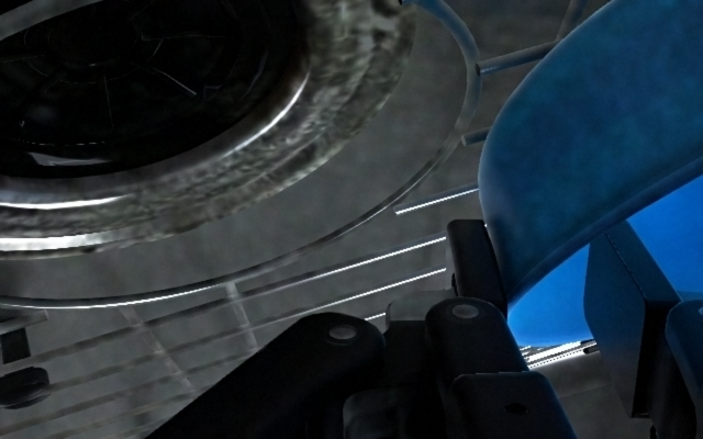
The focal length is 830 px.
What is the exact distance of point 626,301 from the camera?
5.44 inches

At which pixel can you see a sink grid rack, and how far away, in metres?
(17, 373), 0.233 metres

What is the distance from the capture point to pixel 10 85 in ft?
0.586

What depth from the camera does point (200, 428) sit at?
9.7cm

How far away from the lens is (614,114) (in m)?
0.123

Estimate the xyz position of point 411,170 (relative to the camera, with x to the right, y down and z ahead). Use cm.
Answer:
(1.7, -1.4, 23.9)

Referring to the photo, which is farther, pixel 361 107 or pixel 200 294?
pixel 200 294

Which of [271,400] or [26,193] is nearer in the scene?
[271,400]

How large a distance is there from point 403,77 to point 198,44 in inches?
1.87

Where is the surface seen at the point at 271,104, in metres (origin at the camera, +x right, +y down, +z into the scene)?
(-0.019, -0.028, 0.199)

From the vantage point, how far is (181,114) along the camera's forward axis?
201 mm

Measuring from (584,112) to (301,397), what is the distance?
6.2 cm

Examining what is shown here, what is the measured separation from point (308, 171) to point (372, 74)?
4.0 centimetres

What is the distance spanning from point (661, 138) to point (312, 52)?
0.281 ft

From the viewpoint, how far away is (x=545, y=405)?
9.3 centimetres

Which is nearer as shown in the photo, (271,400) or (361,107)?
(271,400)

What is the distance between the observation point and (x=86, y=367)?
29.9 centimetres

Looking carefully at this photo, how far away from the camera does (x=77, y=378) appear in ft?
0.775
